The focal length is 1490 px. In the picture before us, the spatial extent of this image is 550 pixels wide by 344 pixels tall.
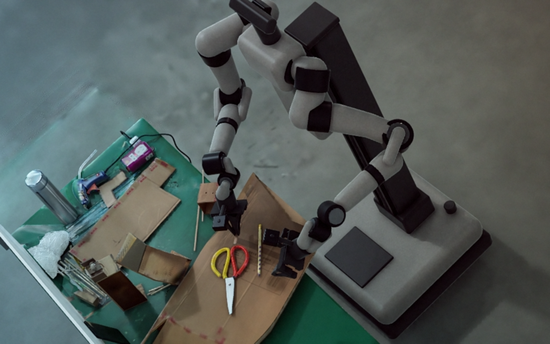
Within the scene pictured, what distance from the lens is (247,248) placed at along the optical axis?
174.86 inches

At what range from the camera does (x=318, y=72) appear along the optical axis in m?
4.046

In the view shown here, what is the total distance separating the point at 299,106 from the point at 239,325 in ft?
2.235

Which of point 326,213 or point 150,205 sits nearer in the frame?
point 326,213

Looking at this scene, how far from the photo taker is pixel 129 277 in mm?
4591

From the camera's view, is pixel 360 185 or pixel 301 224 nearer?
pixel 360 185

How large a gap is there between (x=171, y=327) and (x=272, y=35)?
924mm

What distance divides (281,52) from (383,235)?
1104 mm

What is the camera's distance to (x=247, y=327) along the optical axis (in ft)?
14.042

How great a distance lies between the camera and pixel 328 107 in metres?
4.079

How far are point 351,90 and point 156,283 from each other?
84.1 centimetres

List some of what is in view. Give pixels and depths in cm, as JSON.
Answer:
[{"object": "steel thermos flask", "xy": [46, 193], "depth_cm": 465.5}, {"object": "open brown cardboard box", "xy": [171, 273], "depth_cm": 445.1}, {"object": "scissors", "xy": [230, 289], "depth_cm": 436.1}]

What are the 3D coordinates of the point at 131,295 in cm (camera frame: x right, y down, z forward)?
(-43.0, 37.0, 447.0)

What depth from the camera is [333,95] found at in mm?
4352

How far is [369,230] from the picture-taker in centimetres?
502.1

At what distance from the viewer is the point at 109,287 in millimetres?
4407

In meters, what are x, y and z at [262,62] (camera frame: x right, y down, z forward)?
(-0.035, -0.304, 4.115)

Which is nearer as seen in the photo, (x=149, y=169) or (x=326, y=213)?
(x=326, y=213)
